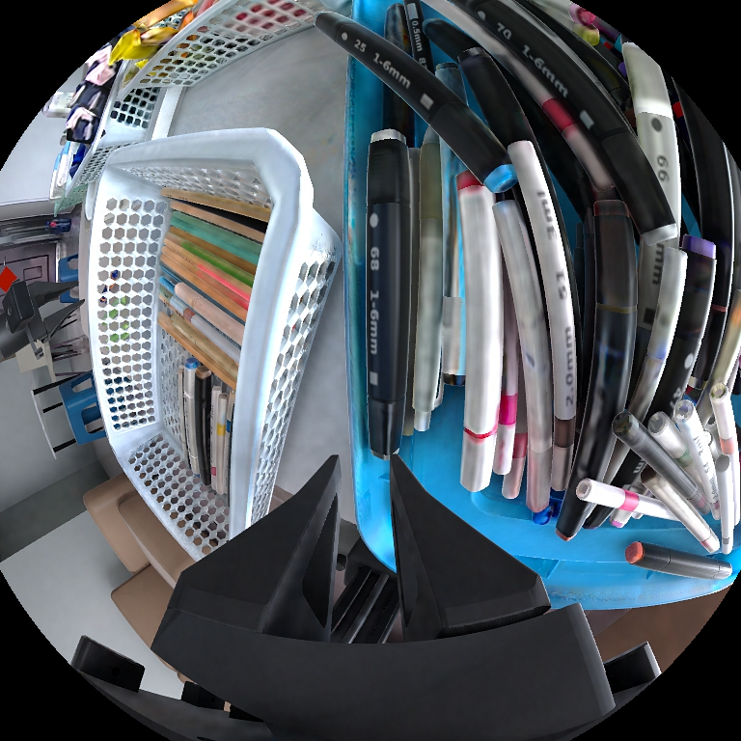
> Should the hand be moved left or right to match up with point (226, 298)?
left
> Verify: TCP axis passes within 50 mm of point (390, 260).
no
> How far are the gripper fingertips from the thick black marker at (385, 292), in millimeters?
approximately 69 mm
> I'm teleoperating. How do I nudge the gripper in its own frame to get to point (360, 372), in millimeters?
3 mm to the left, 20 mm up, 43 mm forward
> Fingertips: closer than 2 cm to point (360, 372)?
no
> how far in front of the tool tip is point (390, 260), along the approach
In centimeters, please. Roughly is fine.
approximately 3 cm
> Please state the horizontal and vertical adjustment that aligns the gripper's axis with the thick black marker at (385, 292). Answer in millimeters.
8 mm to the right, 61 mm up
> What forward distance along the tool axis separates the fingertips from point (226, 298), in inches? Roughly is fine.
approximately 4 in
